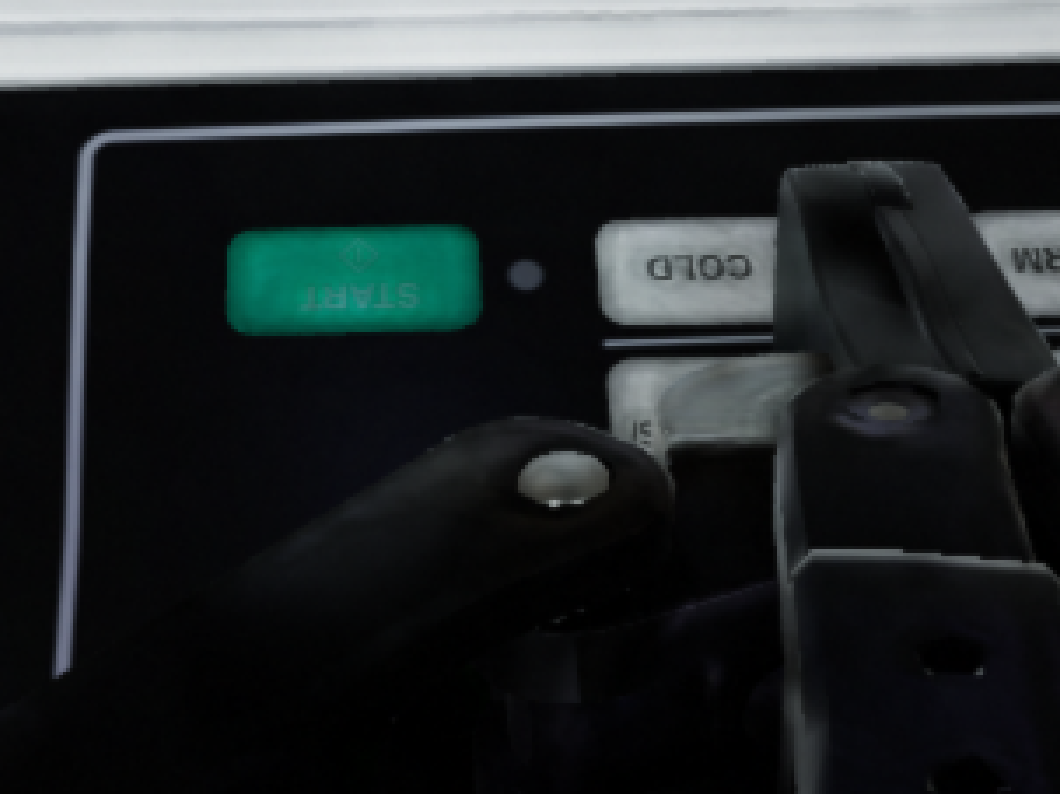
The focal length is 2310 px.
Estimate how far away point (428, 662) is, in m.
0.110
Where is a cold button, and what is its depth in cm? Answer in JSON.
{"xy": [690, 253], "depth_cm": 21.5}
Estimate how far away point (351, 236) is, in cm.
21.7
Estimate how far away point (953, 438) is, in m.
0.122
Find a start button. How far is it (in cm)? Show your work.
Pixel: (428, 267)
Edge pixels: (228, 283), (479, 276)
Size in pixels = sqrt((479 - 228)**2 + (283 - 276)**2) = 251 px
Physical size ~ 2.3 cm
Distance = focal length * physical size / size in pixels = 2310 * 2.3 / 251 = 21.2 cm
